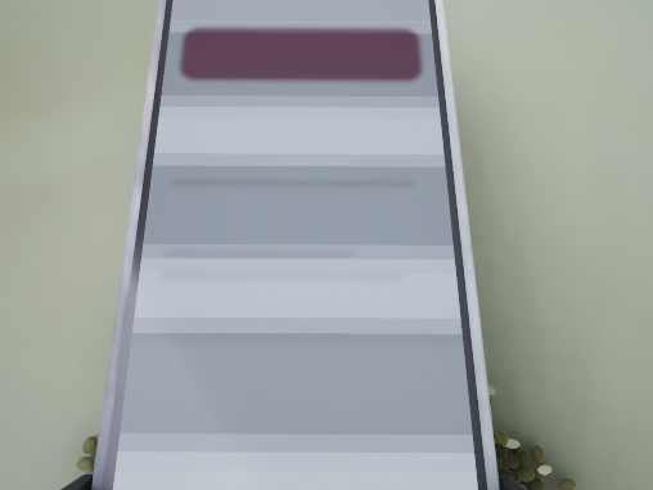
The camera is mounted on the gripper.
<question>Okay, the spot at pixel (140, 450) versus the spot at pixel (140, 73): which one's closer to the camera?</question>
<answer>spot at pixel (140, 450)</answer>
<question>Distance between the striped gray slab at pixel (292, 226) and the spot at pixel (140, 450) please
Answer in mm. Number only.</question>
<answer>53</answer>
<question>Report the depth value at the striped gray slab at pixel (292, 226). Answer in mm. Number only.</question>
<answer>114</answer>
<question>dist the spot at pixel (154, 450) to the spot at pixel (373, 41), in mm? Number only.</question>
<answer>107</answer>
